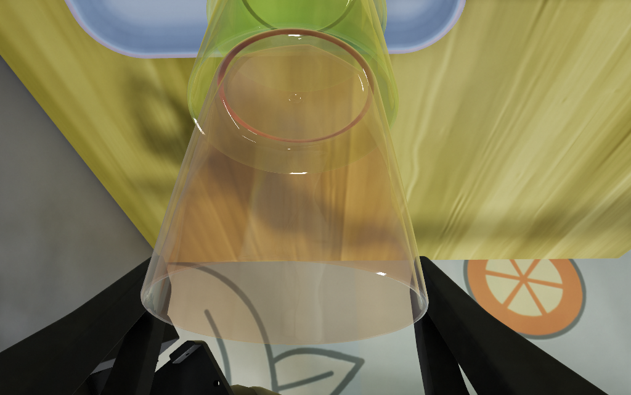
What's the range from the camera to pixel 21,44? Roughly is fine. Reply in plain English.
By my estimate, pixel 21,44 is 28 centimeters from the camera.
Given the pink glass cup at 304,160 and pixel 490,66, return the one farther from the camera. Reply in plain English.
Ranking the pink glass cup at 304,160 and pixel 490,66 by depth, the farther comes out as pixel 490,66.
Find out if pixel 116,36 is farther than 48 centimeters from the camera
no
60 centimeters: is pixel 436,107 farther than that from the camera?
no
